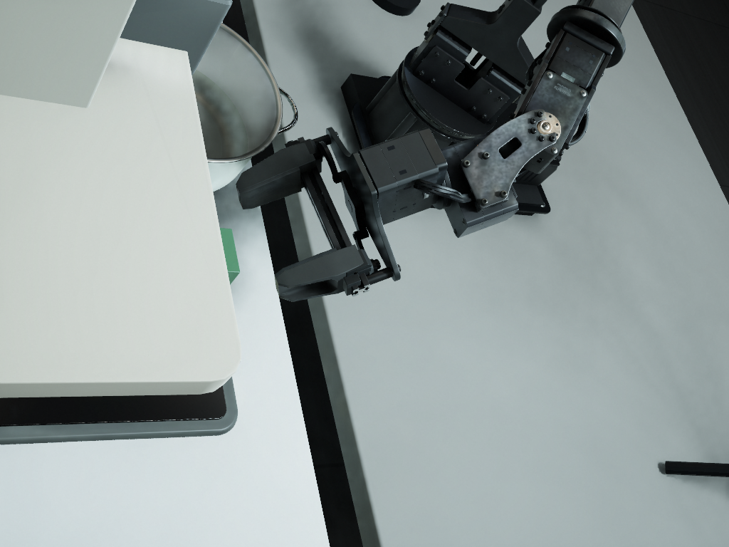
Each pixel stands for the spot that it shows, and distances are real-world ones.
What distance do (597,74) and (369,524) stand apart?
35.1 centimetres

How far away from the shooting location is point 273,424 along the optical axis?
511 mm

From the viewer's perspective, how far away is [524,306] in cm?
85.0

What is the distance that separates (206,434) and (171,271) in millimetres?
296

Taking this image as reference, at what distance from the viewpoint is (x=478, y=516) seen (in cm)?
69.9

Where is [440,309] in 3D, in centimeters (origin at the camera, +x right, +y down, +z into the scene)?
(6.6, 3.1, 79.1)

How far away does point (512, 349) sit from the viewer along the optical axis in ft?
2.664

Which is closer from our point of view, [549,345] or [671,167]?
[549,345]

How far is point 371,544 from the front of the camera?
0.652m

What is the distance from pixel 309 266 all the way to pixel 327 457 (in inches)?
29.24

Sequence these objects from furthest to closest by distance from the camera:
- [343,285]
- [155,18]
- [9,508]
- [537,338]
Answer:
[537,338]
[343,285]
[9,508]
[155,18]

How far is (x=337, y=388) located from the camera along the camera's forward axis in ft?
2.307

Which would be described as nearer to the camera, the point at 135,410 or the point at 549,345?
the point at 135,410

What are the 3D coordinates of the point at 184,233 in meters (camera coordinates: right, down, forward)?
(-0.042, -0.009, 0.212)

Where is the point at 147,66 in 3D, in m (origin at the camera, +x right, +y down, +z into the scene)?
(-0.056, -0.053, 0.233)

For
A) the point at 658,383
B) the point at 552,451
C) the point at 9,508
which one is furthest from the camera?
the point at 658,383

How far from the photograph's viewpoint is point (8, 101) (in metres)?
0.206

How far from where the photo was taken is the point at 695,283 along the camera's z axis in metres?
1.017

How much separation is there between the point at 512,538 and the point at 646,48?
2.626 feet

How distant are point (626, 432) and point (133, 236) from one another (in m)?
0.711

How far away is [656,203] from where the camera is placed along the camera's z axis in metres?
1.061

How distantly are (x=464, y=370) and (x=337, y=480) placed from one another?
1.502 ft

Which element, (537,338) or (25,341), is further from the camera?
(537,338)
